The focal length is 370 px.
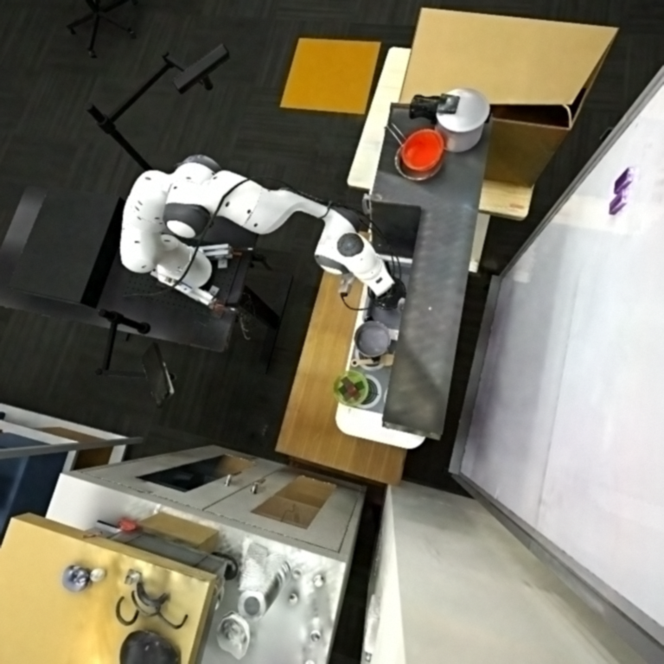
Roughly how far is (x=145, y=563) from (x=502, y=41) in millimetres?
1907

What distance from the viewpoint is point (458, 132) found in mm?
955

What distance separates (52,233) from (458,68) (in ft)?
5.711

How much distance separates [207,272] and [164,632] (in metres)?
1.104

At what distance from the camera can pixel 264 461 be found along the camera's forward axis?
6.740 feet

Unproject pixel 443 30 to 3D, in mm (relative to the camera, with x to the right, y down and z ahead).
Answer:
(410, -1113, 1378)

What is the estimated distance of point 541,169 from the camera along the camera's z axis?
1431mm

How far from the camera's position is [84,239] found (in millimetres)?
1556

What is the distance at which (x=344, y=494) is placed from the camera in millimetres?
1718

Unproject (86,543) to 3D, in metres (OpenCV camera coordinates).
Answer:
(-0.535, 0.459, 0.811)

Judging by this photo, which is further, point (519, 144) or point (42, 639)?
point (519, 144)

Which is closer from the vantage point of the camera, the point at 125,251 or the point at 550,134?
the point at 125,251

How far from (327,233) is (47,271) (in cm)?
127.3

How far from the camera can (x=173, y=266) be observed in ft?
4.276

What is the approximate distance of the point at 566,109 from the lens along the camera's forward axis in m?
1.268

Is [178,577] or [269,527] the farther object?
[269,527]

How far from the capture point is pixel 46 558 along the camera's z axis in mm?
813
